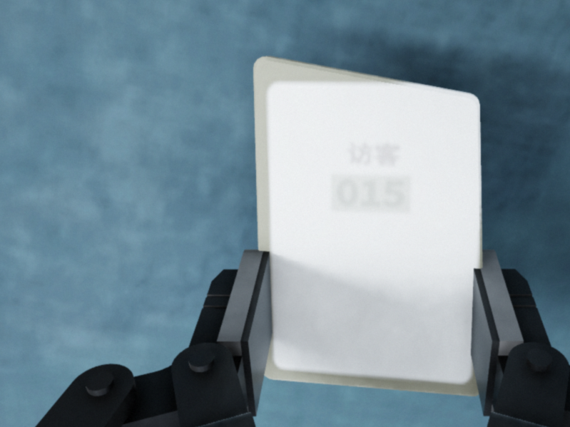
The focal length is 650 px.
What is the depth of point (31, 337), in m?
0.246
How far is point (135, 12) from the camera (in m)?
0.187
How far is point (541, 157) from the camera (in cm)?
21.2
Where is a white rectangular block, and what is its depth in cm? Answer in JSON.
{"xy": [411, 184], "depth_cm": 15.8}
